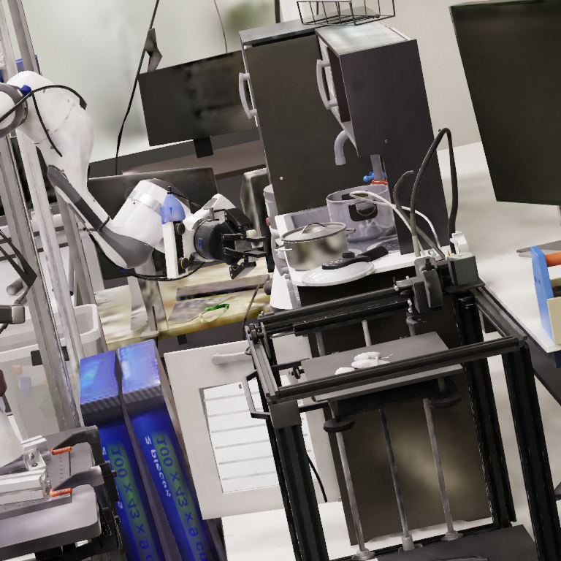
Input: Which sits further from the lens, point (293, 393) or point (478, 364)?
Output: point (478, 364)
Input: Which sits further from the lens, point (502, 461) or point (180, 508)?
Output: point (180, 508)
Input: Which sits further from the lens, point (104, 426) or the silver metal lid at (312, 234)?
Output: point (104, 426)
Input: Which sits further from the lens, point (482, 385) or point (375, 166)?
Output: point (375, 166)
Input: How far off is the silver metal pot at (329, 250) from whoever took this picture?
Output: 3.07 m
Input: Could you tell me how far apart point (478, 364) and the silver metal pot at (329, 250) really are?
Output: 0.34 m
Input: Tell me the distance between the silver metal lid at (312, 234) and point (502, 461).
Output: 0.52 m
